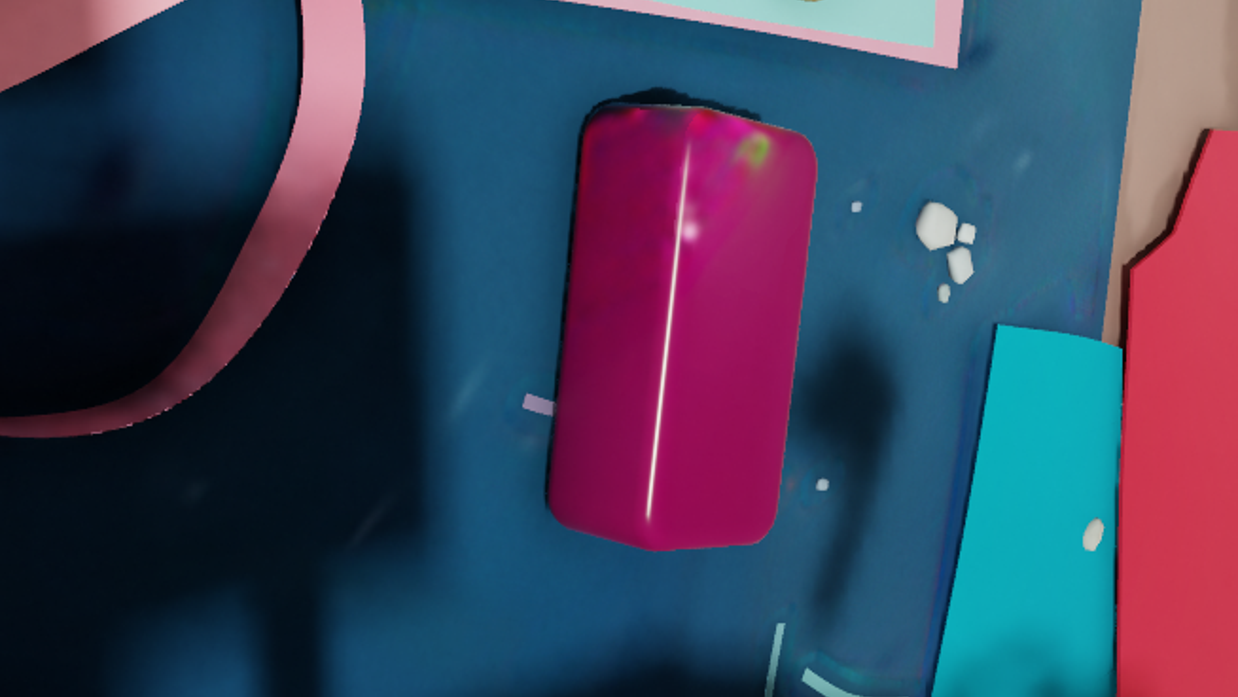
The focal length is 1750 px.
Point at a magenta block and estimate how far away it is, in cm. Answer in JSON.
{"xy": [724, 247], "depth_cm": 34.3}
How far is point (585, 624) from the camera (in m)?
0.38
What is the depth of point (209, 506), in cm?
30.3
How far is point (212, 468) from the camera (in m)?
0.30
